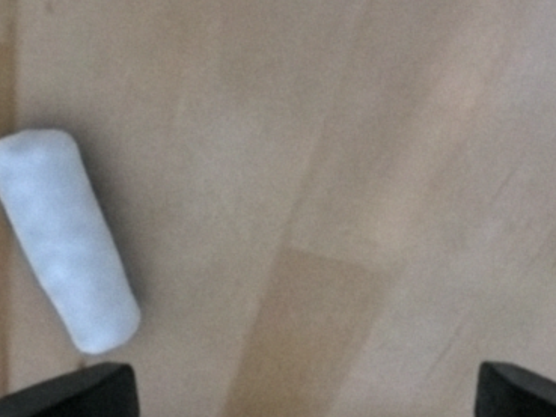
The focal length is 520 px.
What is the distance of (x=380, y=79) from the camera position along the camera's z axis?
162 mm

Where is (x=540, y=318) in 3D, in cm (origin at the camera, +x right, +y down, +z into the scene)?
(10.9, 4.6, 20.5)

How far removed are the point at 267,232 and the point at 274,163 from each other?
2.7 centimetres

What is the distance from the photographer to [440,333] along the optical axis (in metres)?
0.210

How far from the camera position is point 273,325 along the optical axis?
0.209 metres

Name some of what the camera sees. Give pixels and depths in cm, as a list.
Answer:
- white bandage roll (79, 232): 16.2 cm

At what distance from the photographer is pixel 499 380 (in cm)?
6.2

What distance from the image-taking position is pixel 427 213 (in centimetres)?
18.3

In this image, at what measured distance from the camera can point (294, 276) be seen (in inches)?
7.76

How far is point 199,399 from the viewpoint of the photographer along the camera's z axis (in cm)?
23.0

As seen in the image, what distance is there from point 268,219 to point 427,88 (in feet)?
0.225

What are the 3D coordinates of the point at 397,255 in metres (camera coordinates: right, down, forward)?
(0.045, 0.018, 0.192)

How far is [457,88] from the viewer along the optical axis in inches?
6.39

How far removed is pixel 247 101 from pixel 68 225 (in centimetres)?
6.6
